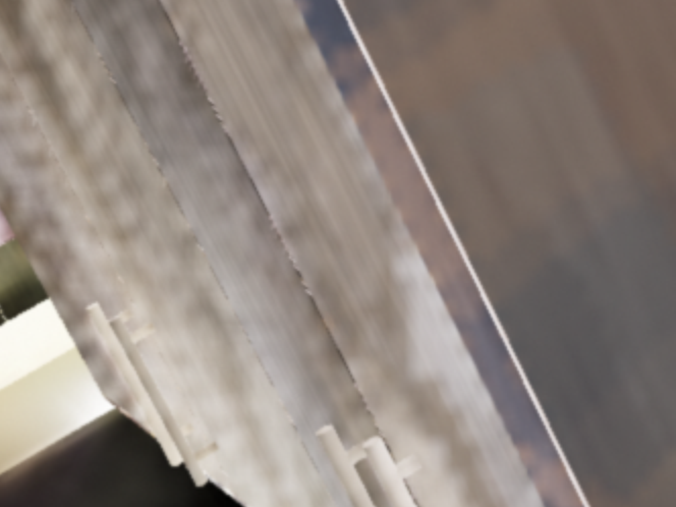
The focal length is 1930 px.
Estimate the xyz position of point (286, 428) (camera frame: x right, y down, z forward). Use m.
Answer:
(-0.039, 0.132, 1.453)

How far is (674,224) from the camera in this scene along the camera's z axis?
0.956 meters

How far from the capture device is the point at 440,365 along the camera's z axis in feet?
3.220

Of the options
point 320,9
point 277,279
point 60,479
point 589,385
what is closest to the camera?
point 320,9

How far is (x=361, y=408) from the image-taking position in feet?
3.909

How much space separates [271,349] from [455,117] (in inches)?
18.22

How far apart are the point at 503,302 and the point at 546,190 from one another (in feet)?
0.188

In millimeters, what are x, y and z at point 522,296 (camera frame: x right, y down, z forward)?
(88, 21, 932)

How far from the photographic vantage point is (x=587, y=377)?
947 millimetres

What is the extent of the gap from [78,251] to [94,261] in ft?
0.241

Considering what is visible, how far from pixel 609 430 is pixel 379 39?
8.86 inches

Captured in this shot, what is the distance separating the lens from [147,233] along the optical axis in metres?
1.550

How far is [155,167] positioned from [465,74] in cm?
50.5

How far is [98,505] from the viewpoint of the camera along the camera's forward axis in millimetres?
3385

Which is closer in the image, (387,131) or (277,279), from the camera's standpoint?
(387,131)

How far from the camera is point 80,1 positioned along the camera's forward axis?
1312 millimetres

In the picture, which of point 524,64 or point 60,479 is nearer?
point 524,64

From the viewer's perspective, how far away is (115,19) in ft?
4.082

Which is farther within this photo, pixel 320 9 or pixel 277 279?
pixel 277 279

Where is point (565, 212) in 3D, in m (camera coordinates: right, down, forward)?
(0.109, -0.020, 0.936)

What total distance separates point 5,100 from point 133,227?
35.2 cm

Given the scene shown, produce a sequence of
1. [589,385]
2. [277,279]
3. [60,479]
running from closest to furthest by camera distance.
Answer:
[589,385] → [277,279] → [60,479]

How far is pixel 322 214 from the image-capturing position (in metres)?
1.035
